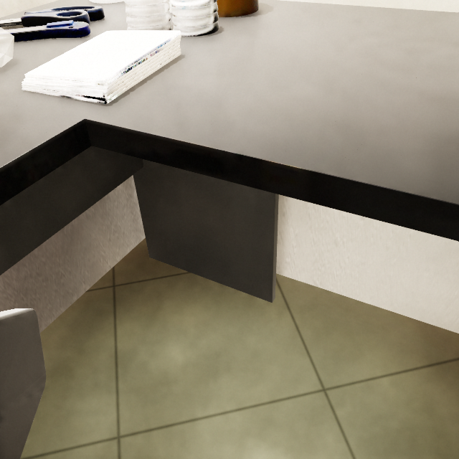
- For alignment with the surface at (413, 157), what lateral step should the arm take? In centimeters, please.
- 10.7 cm to the right
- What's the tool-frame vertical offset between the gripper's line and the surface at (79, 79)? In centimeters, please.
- 4.0 cm up
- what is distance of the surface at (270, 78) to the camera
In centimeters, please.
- 42.0 cm
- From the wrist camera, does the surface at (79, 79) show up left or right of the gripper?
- Left
